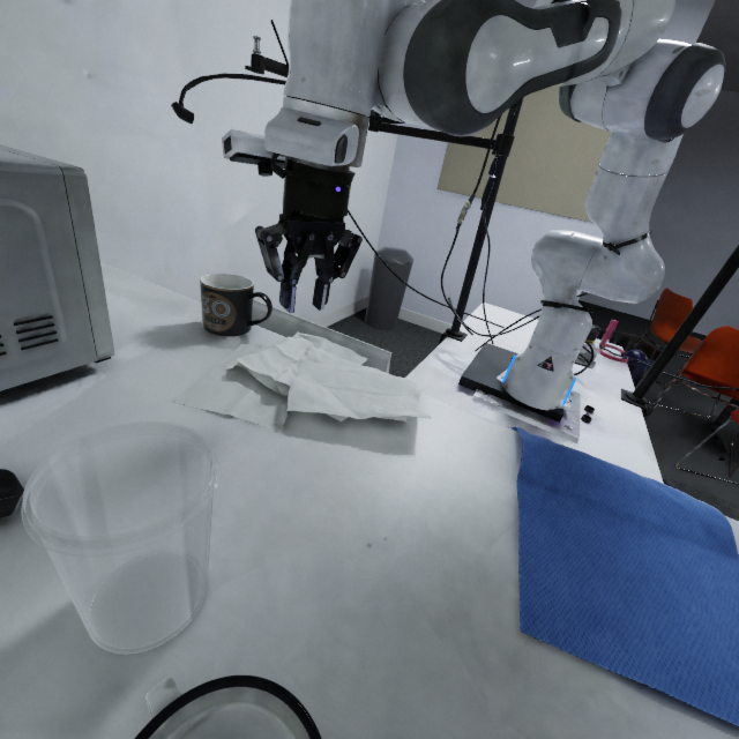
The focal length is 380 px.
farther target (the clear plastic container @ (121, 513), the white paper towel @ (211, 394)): The white paper towel
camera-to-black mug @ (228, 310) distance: 65.5 centimetres
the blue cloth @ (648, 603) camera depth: 35.5 centimetres
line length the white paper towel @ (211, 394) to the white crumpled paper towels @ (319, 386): 14.8 centimetres
